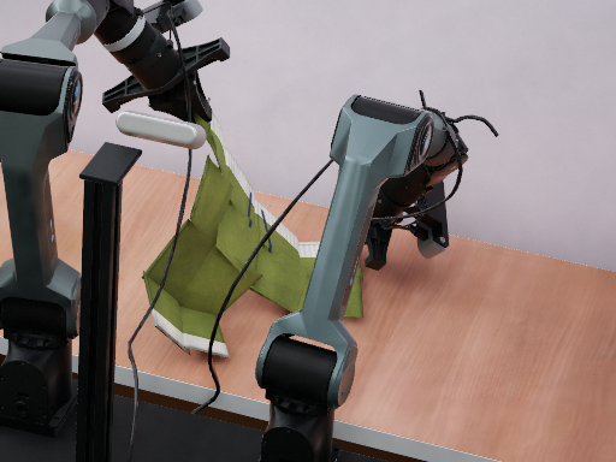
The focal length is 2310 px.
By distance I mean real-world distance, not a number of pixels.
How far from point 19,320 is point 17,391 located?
8.3 centimetres

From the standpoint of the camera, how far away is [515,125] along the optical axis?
9.644ft

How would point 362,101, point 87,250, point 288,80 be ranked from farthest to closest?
point 288,80 → point 362,101 → point 87,250

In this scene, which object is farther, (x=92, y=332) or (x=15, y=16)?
(x=15, y=16)

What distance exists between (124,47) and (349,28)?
1.294 ft

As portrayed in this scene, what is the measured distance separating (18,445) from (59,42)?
469 mm

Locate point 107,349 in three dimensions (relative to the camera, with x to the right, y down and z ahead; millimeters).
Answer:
(-201, 119, 2318)

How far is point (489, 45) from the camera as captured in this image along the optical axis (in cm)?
289.5

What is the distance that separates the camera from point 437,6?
113.76 inches

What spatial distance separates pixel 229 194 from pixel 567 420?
1.611 ft

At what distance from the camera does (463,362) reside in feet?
9.165

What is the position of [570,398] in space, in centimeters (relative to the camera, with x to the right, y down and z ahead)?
(31.3, 20.0, 274.7)

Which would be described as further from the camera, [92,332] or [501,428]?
[501,428]

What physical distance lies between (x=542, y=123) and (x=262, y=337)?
45.7cm

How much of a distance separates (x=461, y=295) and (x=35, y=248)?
658mm

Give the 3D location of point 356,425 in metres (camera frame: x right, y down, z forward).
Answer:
(0.056, 0.224, 2.669)

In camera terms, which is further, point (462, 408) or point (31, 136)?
point (462, 408)

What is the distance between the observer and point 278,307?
2865 mm

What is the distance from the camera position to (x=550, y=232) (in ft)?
9.848

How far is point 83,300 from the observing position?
2.291 m

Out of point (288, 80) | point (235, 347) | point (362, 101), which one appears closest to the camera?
point (362, 101)

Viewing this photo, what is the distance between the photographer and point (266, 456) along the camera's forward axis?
252.1cm

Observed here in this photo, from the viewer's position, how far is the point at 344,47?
116.41 inches
